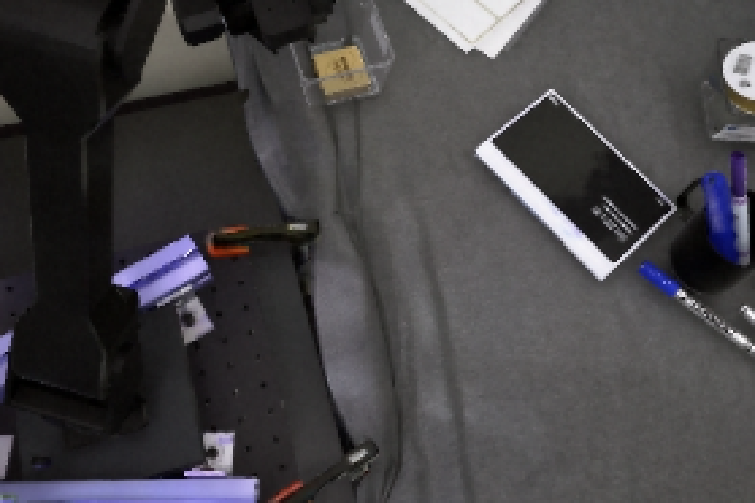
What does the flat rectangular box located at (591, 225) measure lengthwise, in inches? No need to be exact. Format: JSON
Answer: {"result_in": 8}
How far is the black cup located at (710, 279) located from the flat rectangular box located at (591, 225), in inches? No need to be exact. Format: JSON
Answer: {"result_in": 5}
